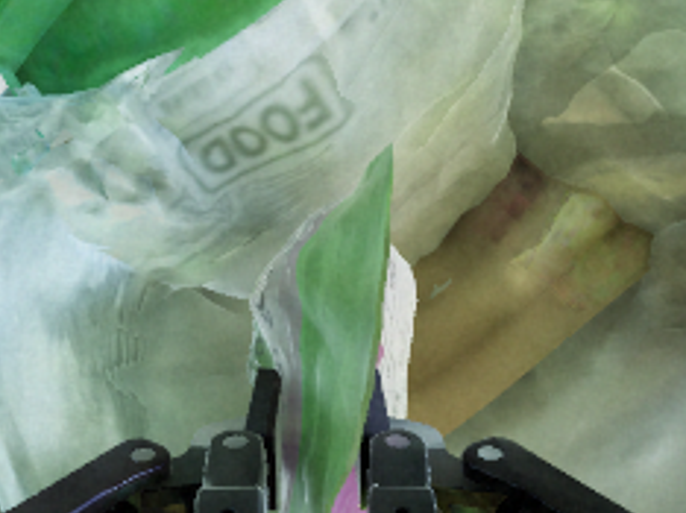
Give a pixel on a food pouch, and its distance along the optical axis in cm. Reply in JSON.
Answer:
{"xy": [326, 335], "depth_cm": 14.4}

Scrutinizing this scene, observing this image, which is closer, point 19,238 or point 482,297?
point 19,238

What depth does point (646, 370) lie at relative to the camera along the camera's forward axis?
249 mm

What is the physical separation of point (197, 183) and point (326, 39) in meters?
0.047

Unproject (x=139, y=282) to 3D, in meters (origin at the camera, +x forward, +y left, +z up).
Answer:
(0.188, 0.058, -0.008)

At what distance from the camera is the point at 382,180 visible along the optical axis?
5.19 inches

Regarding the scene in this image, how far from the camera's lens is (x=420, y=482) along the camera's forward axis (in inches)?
4.88

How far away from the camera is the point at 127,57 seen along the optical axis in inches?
5.58

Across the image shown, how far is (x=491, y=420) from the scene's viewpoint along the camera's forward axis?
32.6cm

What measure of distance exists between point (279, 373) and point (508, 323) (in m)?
0.184

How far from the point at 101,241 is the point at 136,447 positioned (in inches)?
2.32

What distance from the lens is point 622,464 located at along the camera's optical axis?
8.19 inches

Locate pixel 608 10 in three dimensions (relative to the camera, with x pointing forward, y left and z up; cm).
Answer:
(20.1, -8.7, 8.0)

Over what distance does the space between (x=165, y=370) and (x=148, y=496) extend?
74 mm

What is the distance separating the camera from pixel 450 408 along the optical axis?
31.8 cm

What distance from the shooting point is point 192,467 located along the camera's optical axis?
137 mm
